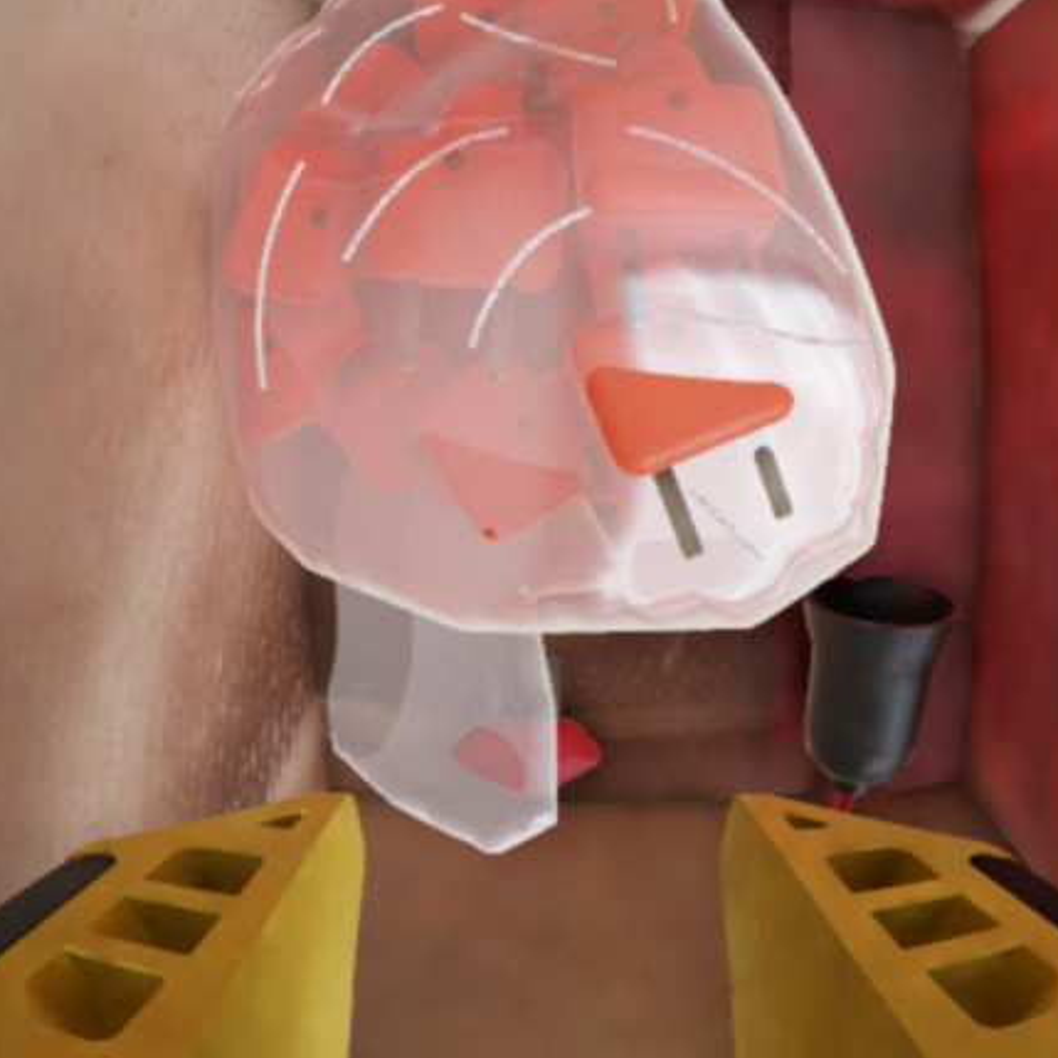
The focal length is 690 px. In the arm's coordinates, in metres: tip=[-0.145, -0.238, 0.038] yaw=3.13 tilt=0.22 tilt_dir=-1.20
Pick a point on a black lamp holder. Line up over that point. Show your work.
Black lamp holder: pixel (849, 686)
Where the gripper would land: (570, 610)
Error right in the image ≈ 0.068 m
Error up in the image ≈ -0.007 m
Image right, in the arm's axes = (cos(yaw), sin(yaw)) = (cos(3.13), sin(3.13)) = (-1.000, 0.012)
Image up, in the arm's axes = (-sin(yaw), cos(yaw)) = (-0.012, -1.000)
Move = error right × image right + error up × image up = 0.068 × (-1.000, 0.012) + (-0.007) × (-0.012, -1.000) = (-0.068, 0.008) m
New position = tip + move = (-0.145, -0.238) + (-0.068, 0.008) = (-0.213, -0.230) m
Length of the move = √((-0.068)² + 0.008²) = 0.068 m
Lined up before moving (within 0.02 m)? 0.068 ≥ 0.02, so no
